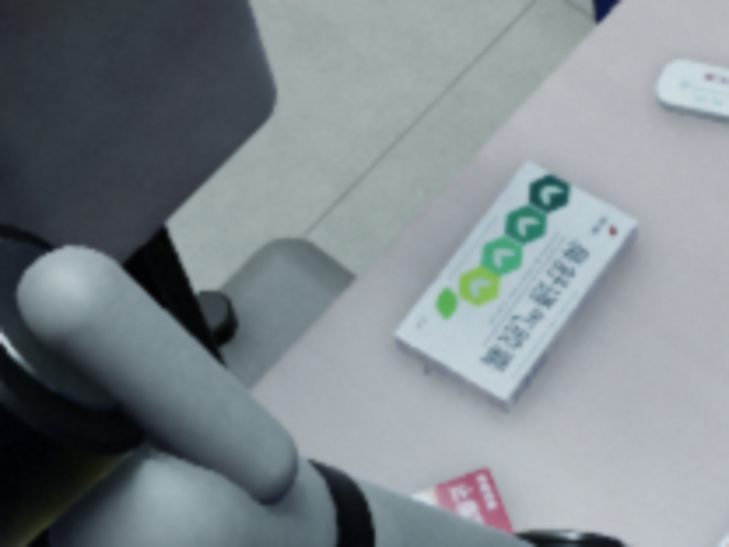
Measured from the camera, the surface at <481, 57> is 2.26 meters away.
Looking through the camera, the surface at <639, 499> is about 1.24 meters away.
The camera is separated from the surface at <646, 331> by 1.28 meters.
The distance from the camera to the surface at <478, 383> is 1.26 meters.
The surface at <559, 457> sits 1.26 meters from the camera.
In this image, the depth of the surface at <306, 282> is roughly 1.94 meters.
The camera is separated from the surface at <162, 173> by 1.17 meters.
